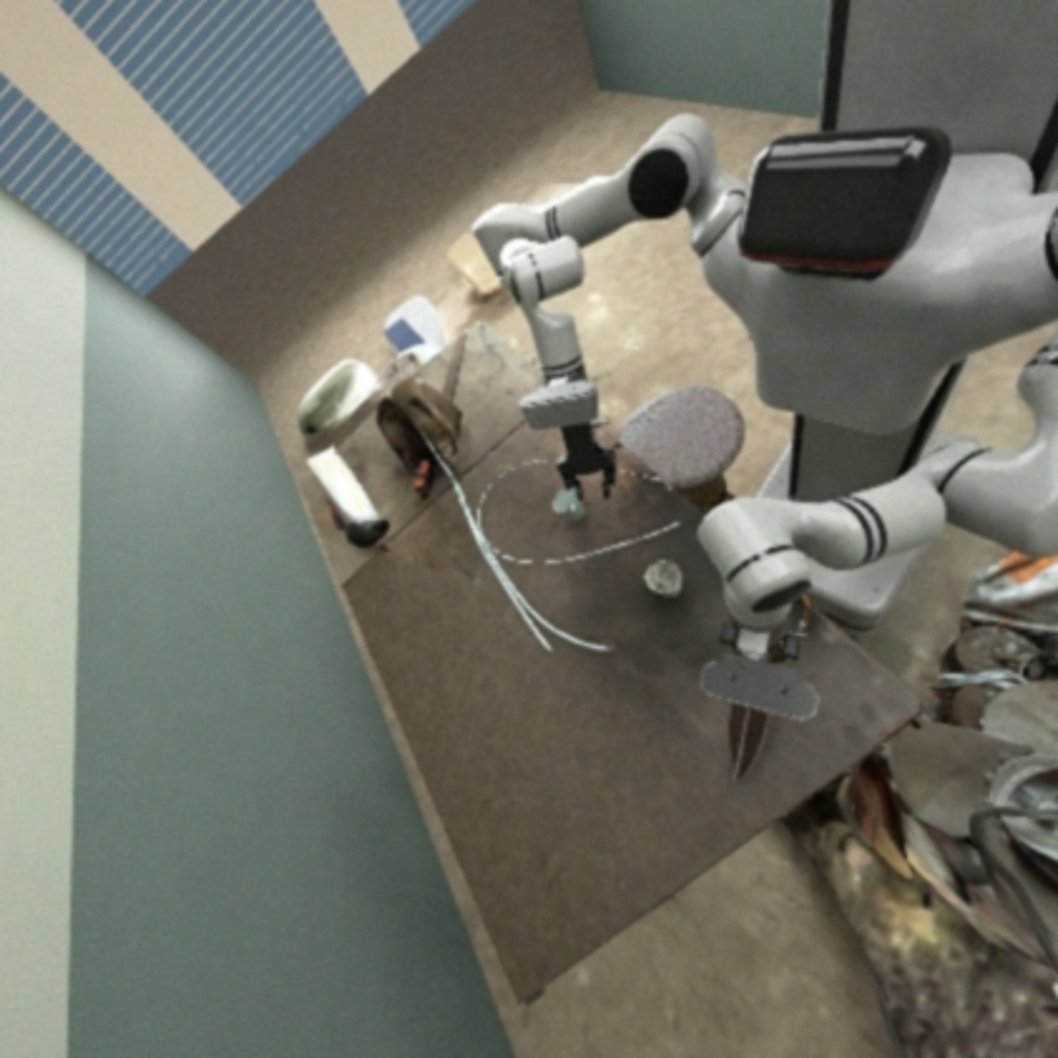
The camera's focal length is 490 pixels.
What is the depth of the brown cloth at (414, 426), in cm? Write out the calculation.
Real span ≈ 18.0 cm
Opposite edges: (389, 444), (452, 402)
Span in pixels = sqrt((452 - 389)^2 + (444 - 402)^2) = 76 px
Depth = focal length * real span / span in pixels = 490 * 18.0 / 76 = 116.1 cm
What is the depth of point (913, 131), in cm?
37.3
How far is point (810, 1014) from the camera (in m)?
1.081
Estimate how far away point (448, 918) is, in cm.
141.0
